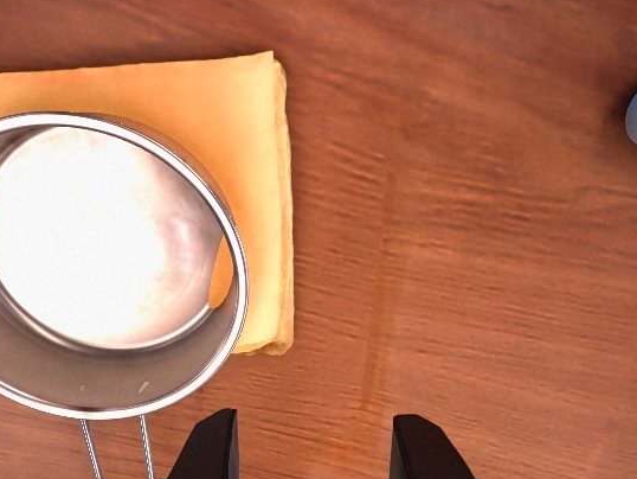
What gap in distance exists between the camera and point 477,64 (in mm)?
180

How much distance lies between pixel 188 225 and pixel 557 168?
12.3 cm

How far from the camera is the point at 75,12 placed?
6.63 inches

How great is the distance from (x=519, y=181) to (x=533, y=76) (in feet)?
0.11

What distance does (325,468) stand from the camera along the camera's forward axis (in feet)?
0.79

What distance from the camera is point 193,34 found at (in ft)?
0.57

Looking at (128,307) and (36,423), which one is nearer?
(128,307)

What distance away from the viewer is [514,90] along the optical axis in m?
0.18

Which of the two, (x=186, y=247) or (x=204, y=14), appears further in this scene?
(x=186, y=247)

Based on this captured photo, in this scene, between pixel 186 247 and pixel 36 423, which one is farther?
pixel 36 423

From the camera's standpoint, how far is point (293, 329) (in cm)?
21.1

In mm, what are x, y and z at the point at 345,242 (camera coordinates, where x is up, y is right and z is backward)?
(-1, 9, -201)

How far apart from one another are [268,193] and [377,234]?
4.1 centimetres

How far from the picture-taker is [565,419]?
23.5 centimetres

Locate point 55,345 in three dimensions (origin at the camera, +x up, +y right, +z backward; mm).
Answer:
(-38, -93, -201)

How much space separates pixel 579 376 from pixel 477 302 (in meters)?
0.05

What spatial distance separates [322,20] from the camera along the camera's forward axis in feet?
0.57
